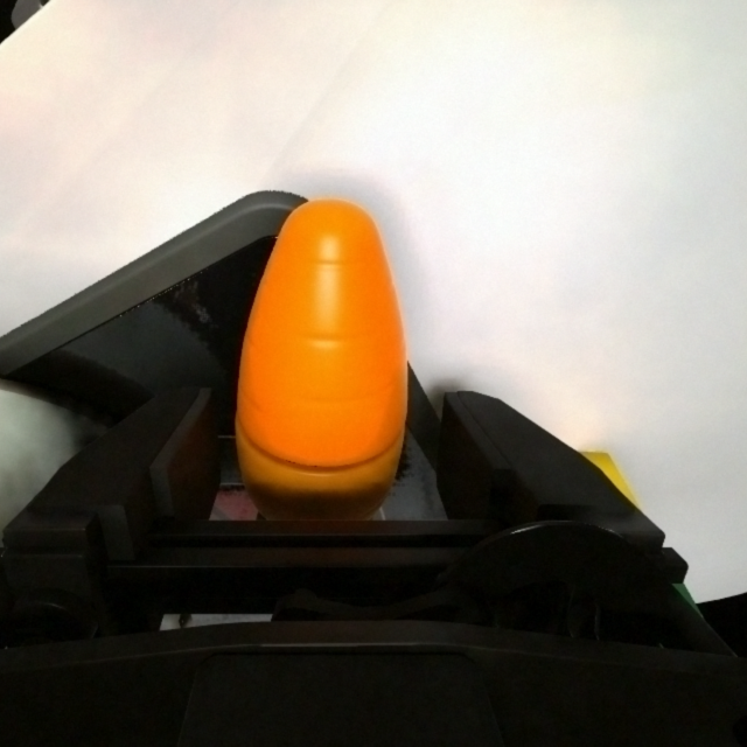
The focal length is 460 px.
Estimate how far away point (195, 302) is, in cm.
10.9
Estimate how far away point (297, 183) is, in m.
0.094
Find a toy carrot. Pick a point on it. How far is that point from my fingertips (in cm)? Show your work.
Where the fingertips would meet: pixel (328, 432), depth ≈ 10.9 cm
Toy carrot: pixel (322, 386), depth ≈ 8.0 cm
Forward = object depth - fingertip depth = 8.0 - 10.9 = -2.9 cm
Right of the fingertips ≈ -0.2 cm
Down from the fingertips ≈ -1.1 cm
Total distance = sqrt(forward^2 + right^2 + down^2) = sqrt((-2.9)^2 + (-0.2)^2 + (-1.1)^2) = 3.1 cm
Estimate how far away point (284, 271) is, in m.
0.078
